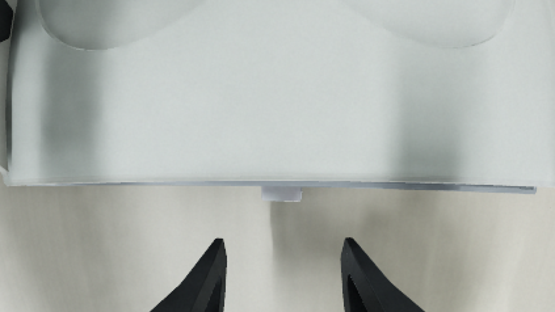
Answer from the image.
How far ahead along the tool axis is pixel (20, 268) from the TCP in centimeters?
1.8 centimetres
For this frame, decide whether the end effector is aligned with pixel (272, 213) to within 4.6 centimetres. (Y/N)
Y
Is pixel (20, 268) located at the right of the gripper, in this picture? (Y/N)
N
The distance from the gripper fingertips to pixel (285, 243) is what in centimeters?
4.8 centimetres
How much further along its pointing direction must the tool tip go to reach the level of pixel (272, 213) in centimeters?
4.2 centimetres
